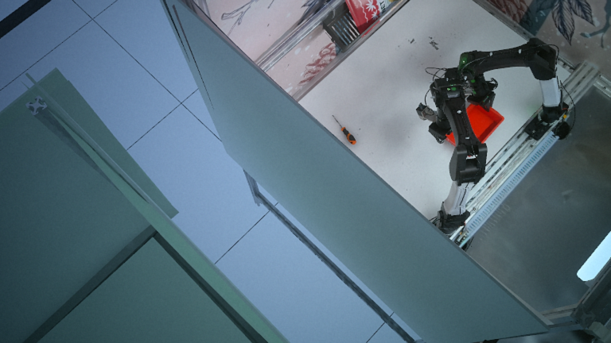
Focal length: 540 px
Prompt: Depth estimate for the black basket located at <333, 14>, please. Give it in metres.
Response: 1.82 m.

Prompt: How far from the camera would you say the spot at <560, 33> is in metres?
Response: 2.18 m.

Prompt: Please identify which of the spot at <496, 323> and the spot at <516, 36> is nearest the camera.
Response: The spot at <496, 323>.

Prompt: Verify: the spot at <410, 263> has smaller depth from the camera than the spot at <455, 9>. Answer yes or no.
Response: Yes.

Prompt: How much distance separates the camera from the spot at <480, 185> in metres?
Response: 2.03 m.

